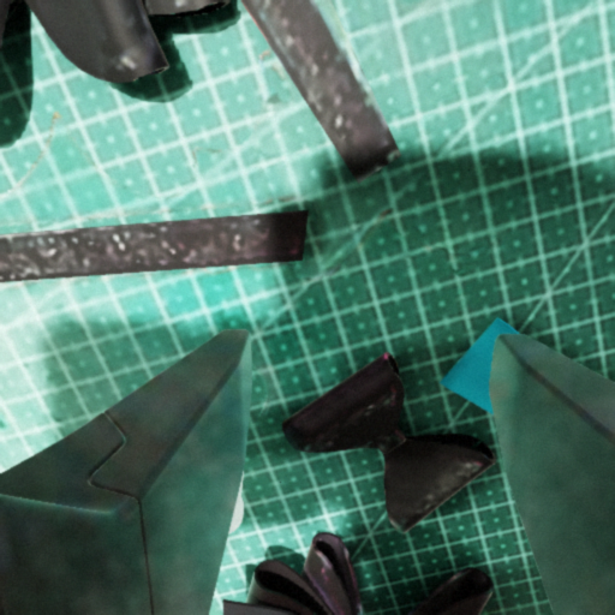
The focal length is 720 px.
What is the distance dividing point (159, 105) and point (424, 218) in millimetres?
64

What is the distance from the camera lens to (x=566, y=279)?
173 millimetres

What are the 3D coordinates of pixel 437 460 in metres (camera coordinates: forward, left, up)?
(0.189, -0.034, -0.040)

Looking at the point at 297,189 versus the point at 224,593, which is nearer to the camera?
the point at 297,189

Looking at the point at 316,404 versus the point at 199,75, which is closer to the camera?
the point at 199,75

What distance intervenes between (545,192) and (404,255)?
0.04m

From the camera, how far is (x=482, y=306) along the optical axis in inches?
6.92

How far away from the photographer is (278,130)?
0.519 ft

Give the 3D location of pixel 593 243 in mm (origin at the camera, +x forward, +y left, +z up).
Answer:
(169, -67, 15)

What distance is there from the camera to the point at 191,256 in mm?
168

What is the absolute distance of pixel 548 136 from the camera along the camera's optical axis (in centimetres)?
15.8

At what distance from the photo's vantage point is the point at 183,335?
18.0 centimetres

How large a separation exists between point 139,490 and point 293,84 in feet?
0.37

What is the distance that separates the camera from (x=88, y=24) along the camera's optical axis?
5.25 inches

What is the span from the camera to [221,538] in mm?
93

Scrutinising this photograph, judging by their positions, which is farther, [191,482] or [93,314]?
[93,314]

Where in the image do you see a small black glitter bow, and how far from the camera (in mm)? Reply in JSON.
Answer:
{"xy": [364, 410], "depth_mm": 178}

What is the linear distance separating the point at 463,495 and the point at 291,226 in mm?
92
